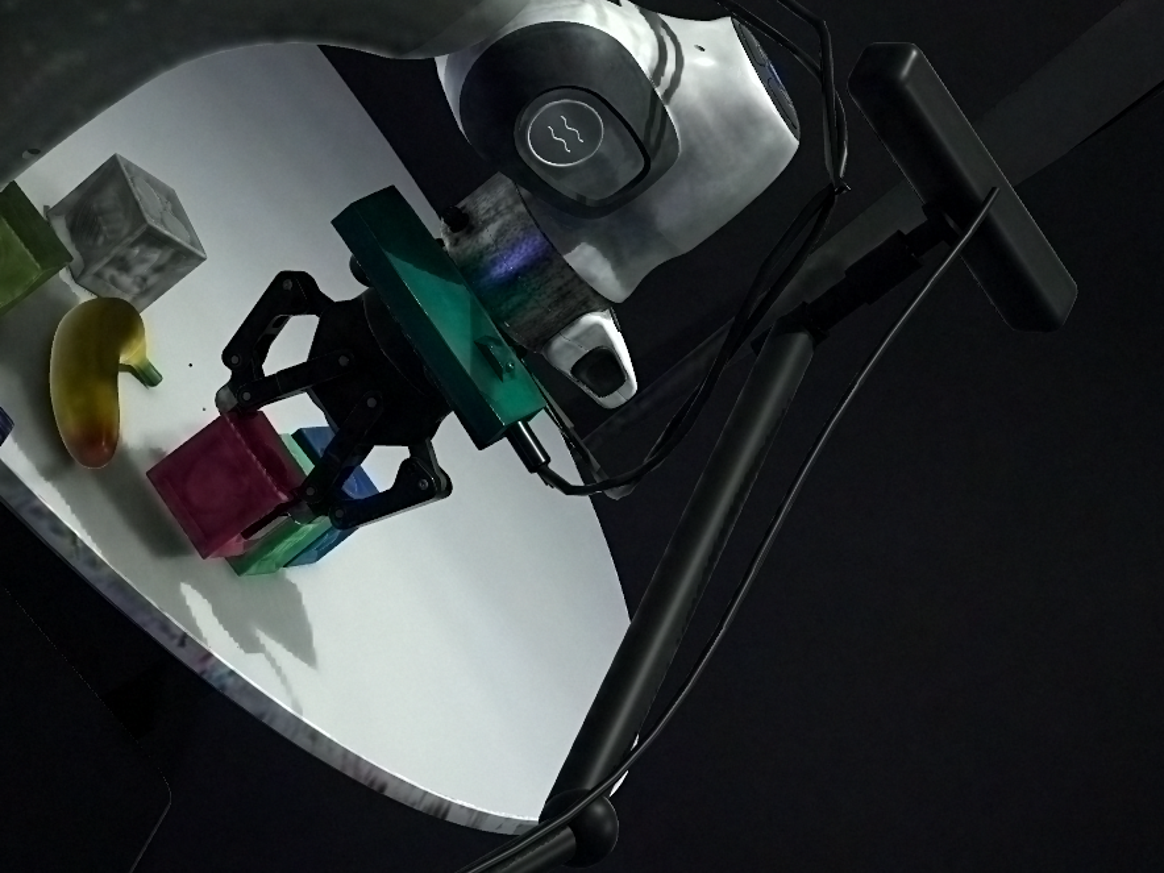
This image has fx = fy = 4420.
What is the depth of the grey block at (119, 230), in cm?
242.0
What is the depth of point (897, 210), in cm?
323.0
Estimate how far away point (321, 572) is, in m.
2.421
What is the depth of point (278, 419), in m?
2.521
